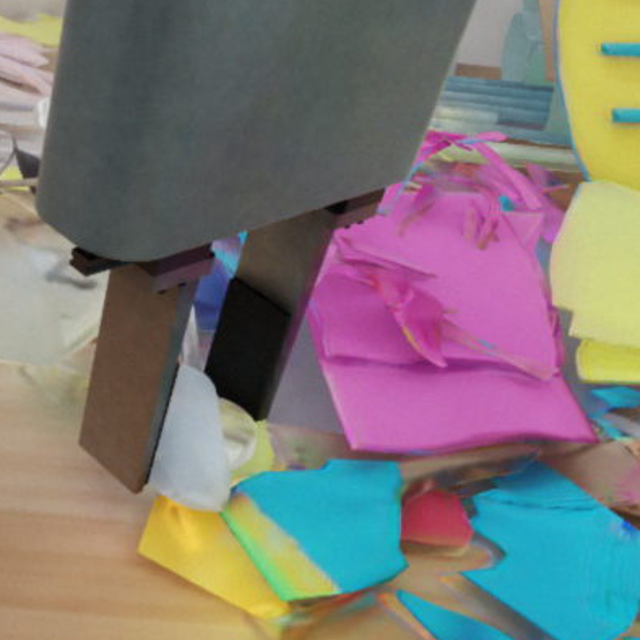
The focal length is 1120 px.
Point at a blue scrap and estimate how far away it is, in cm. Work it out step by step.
Pixel: (540, 536)
Edge pixels: (472, 497), (638, 612)
Size in pixels = sqrt((638 - 472)^2 + (612 - 497)^2) = 202 px
True size ≈ 6.4 cm
Distance from the camera = focal length * true size / size in pixels = 1120 * 6.4 / 202 = 35.5 cm
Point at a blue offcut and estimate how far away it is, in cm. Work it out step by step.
Pixel: (312, 515)
Edge pixels: (240, 545), (400, 513)
Size in pixels = sqrt((400 - 240)^2 + (545 - 513)^2) = 163 px
True size ≈ 5.7 cm
Distance from the camera = focal length * true size / size in pixels = 1120 * 5.7 / 163 = 39.2 cm
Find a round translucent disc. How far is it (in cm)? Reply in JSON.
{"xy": [237, 431], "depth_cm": 39.6}
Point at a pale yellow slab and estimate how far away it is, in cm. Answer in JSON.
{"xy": [627, 302], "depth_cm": 46.2}
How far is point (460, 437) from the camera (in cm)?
39.6
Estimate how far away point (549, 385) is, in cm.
42.7
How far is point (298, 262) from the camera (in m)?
0.389
